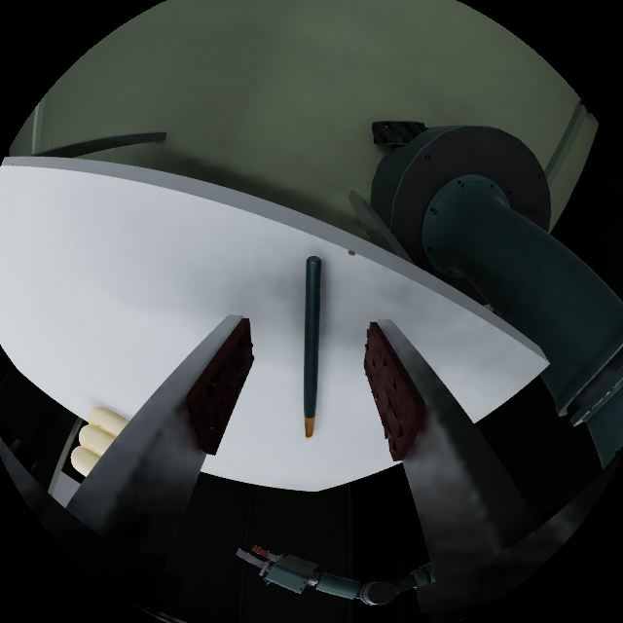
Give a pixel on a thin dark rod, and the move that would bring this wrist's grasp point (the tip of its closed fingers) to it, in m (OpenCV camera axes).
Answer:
(316, 291), offset (0.003, -0.017, 0.005)

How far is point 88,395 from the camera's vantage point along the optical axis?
191 millimetres

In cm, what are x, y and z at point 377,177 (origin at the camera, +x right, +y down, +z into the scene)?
(16.9, -34.3, 52.5)

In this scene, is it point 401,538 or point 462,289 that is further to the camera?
point 401,538

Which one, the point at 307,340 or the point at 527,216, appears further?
the point at 527,216

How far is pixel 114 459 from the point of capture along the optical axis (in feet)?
0.06

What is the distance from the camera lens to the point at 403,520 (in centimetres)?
85.8

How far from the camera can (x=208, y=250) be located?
0.254ft

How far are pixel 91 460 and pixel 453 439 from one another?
0.33m

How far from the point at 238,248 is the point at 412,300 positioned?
0.07m

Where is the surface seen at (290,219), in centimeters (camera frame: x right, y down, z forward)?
(-0.7, -3.2, 7.7)

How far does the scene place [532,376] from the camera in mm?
132

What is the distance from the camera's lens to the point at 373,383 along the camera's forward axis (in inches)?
2.51

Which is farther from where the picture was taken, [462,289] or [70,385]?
[462,289]

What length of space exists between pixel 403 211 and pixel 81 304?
495 millimetres

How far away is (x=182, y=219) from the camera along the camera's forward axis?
70mm

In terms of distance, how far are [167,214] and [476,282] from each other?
417 mm

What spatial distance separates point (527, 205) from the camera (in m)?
0.36
